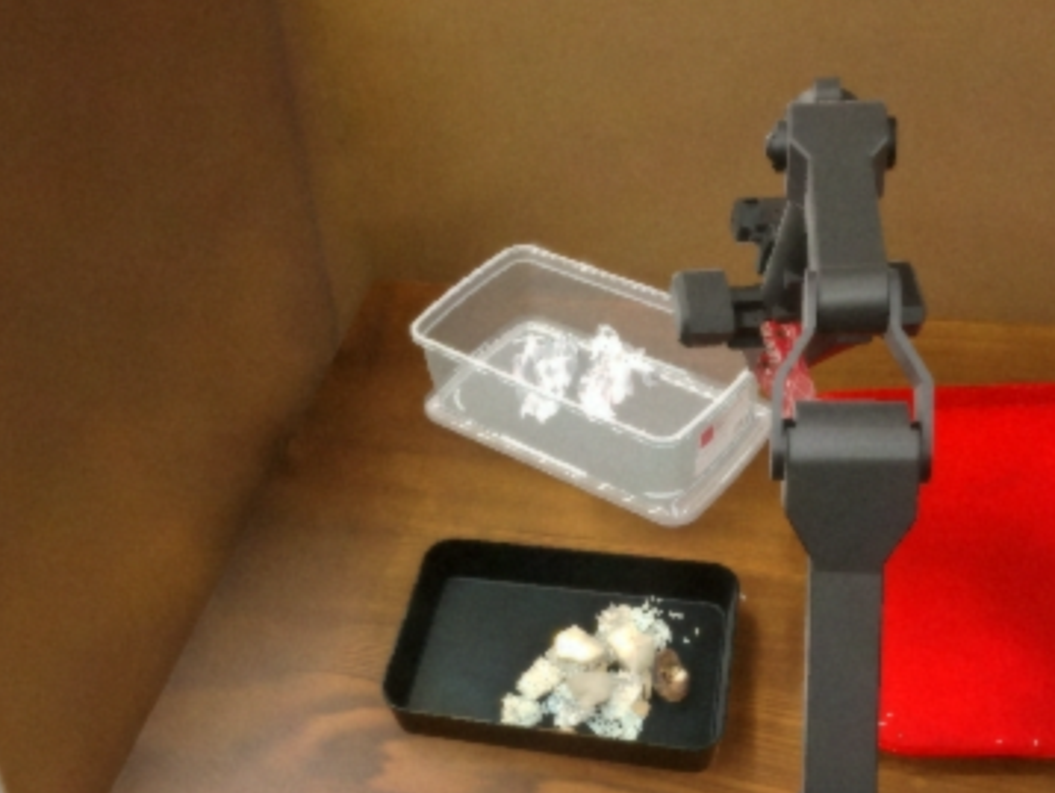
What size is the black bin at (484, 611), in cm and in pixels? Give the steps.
True size ~ 27.3 cm
Opposite edges: (398, 633), (730, 670)
Size in the image = sqrt((730 - 398)**2 + (670 - 633)**2) = 334 px
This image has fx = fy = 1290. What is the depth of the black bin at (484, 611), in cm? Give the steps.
Distance = focal length * true size / size in the image = 1290 * 27.3 / 334 = 105.4 cm
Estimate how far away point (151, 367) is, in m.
1.049
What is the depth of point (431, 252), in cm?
148.9
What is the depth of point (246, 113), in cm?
117.8
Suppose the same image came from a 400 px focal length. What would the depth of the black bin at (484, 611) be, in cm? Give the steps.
Distance = focal length * true size / size in the image = 400 * 27.3 / 334 = 32.7 cm
